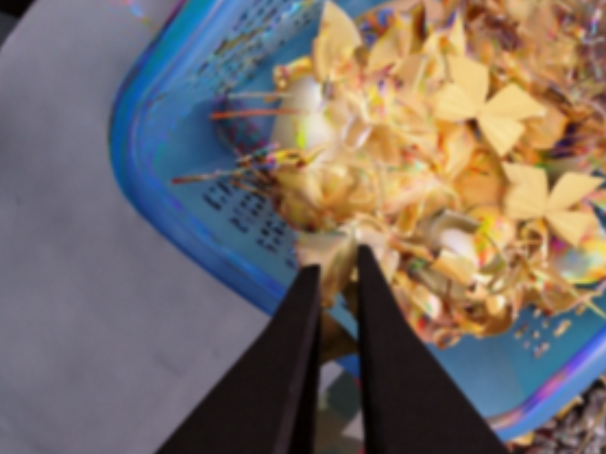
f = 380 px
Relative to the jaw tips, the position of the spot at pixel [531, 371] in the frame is lower.
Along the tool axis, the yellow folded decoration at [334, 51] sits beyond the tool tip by 76 millimeters.
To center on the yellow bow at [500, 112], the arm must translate right.
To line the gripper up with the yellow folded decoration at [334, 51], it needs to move 3 millimeters left.
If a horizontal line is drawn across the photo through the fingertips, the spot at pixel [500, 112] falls above it.
